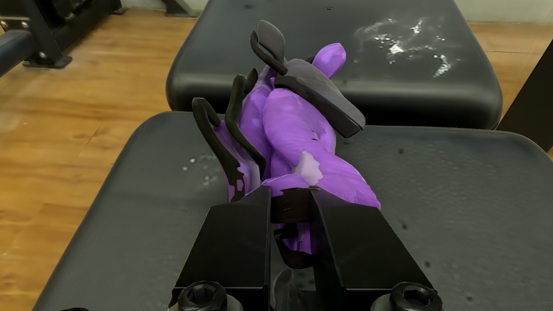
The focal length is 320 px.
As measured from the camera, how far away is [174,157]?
0.548ft

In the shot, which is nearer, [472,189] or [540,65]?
[472,189]

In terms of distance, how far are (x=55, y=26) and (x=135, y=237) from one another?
126.3 cm

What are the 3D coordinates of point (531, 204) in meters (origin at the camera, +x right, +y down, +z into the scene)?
(0.116, 0.022, 0.146)

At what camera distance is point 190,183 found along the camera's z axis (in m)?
0.16

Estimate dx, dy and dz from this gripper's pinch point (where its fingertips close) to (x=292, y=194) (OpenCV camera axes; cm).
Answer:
(0.1, 0.0, -1.6)

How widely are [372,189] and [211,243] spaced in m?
0.11

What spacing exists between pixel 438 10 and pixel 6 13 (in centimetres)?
121.3

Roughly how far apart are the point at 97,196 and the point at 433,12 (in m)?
0.28

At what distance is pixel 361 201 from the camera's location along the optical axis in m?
0.09

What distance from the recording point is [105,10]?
131.5cm

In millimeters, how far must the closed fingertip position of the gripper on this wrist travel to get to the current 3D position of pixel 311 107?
46

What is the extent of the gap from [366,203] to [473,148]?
4.31 inches

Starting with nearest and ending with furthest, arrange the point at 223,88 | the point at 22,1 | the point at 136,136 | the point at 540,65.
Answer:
the point at 136,136 < the point at 223,88 < the point at 540,65 < the point at 22,1

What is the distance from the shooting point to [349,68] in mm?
221

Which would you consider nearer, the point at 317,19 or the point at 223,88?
the point at 223,88

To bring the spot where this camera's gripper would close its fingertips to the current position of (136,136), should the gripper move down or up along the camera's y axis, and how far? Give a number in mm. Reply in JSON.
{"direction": "up", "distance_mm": 21}

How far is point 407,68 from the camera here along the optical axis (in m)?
0.22

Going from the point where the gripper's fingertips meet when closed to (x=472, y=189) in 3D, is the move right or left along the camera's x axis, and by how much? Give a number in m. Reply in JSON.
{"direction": "right", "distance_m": 0.088}

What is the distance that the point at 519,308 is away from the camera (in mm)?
119

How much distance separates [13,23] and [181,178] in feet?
3.86

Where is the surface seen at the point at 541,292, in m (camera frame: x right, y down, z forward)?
(0.101, 0.052, 0.122)

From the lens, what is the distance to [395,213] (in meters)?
0.14

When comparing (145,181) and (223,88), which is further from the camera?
(223,88)

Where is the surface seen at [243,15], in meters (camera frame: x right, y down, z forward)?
(-0.028, -0.120, 0.276)

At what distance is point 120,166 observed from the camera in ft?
0.55

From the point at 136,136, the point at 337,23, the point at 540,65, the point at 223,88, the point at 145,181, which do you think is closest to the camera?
the point at 145,181
